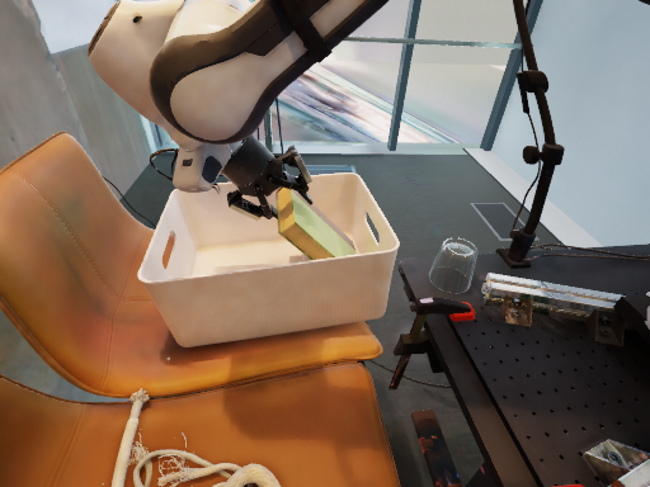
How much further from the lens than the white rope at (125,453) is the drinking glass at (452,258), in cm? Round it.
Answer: Approx. 16 centimeters.
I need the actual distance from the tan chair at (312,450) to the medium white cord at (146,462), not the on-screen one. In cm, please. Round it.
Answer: Approx. 21 centimeters.
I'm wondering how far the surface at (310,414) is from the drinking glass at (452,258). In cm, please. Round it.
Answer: Approx. 34 centimeters.
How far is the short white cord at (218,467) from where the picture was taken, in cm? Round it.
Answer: Approx. 42 centimeters.
